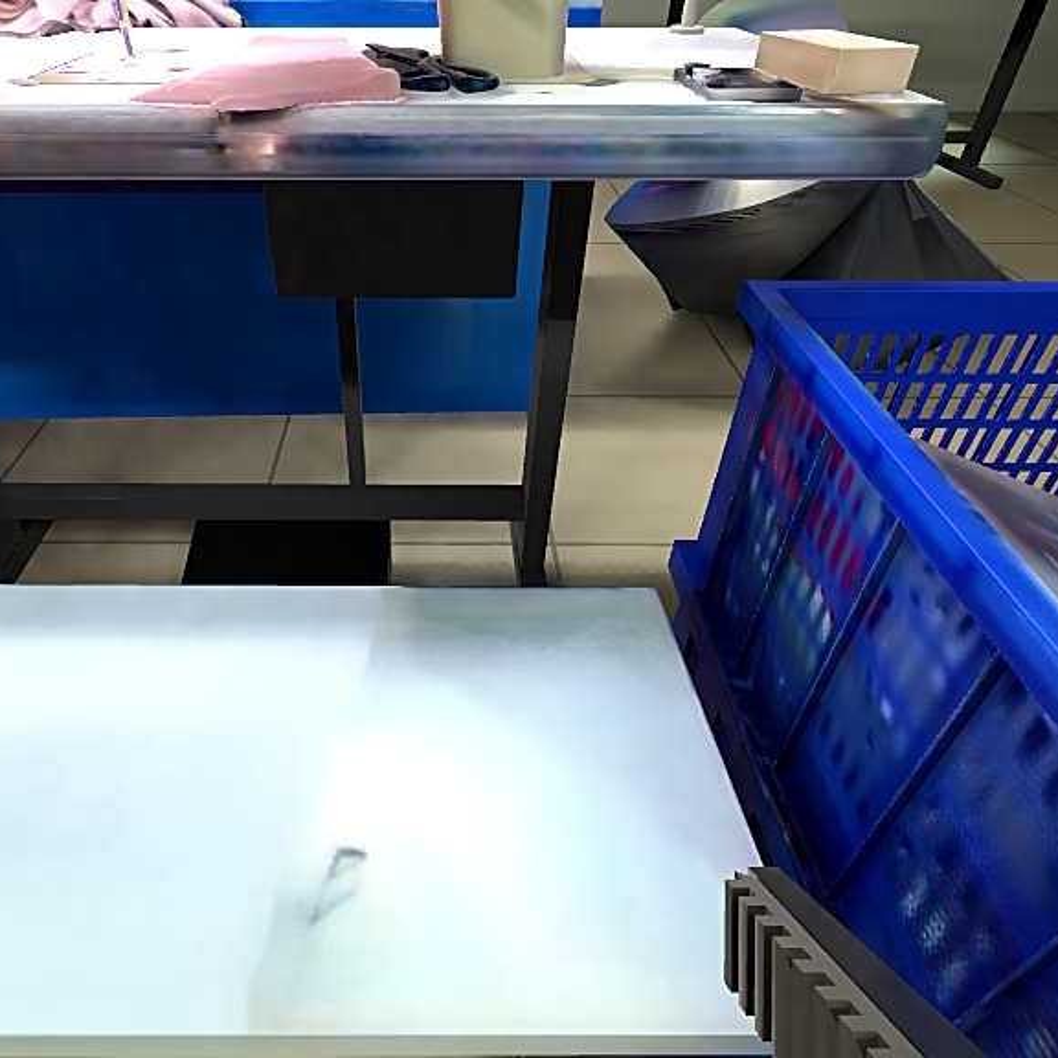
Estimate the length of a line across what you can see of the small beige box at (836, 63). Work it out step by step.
True size ≈ 12.2 cm
Endpoints: (758, 49), (909, 76)
Apparent size = sqrt((909 - 758)^2 + (76 - 49)^2) = 153 px
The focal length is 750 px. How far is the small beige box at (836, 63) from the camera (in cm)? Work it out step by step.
Depth = focal length * true size / apparent size = 750 * 12.2 / 153 = 59.8 cm
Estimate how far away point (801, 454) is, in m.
0.570
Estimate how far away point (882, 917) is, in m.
0.463
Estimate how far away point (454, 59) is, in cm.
63.2
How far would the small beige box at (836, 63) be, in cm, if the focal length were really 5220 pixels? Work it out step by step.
Depth = focal length * true size / apparent size = 5220 * 12.2 / 153 = 416.2 cm
